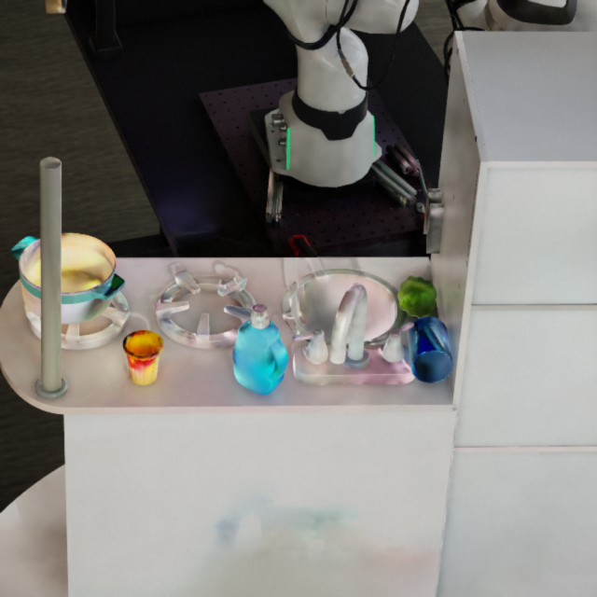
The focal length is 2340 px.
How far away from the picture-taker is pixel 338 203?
12.543 ft

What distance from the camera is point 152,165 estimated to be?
12.804ft

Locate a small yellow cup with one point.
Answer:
(139, 357)

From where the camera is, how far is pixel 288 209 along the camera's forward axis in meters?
3.807

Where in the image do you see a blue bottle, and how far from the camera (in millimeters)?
[267, 363], 2940 millimeters

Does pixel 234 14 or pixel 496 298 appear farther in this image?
pixel 234 14

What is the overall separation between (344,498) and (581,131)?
1.987 ft

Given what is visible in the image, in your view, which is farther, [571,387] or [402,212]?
[402,212]

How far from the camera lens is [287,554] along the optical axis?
10.292ft

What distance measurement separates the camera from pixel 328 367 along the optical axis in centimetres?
299.9

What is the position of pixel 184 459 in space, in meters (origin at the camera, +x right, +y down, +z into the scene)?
(-0.147, 0.207, 3.014)

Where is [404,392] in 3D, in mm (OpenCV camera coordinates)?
(136, 120, 2994)

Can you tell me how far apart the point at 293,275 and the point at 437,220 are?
0.225m

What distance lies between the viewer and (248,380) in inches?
116.85

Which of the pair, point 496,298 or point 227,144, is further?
point 227,144

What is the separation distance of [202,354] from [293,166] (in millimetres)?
817

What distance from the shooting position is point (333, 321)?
3.180 meters

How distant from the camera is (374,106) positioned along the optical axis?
403.3cm

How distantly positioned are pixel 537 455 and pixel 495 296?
284 mm
